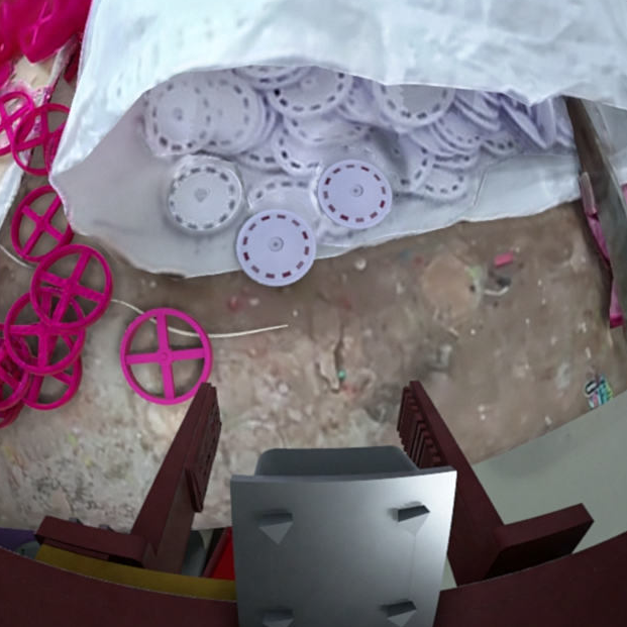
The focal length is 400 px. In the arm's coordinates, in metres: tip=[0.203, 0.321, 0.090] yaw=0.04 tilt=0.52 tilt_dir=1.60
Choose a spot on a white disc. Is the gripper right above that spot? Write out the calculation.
White disc: pixel (281, 248)
Spot straight below the gripper: (303, 387)
Error right in the image ≈ -0.013 m
Error up in the image ≈ 0.089 m
Image right, in the arm's axes = (cos(yaw), sin(yaw)) = (cos(0.04), sin(0.04)) = (0.999, 0.040)
Image up, in the arm's axes = (-sin(yaw), cos(yaw)) = (-0.040, 0.999)
Move = error right × image right + error up × image up = -0.013 × (0.999, 0.040) + 0.089 × (-0.040, 0.999) = (-0.017, 0.088) m
New position = tip + move = (0.203, 0.321) + (-0.017, 0.088) = (0.186, 0.409) m
Distance to move = √((-0.017)² + 0.088²) = 0.090 m
Lined up (within 0.02 m)? 0.090 ≥ 0.02, so no
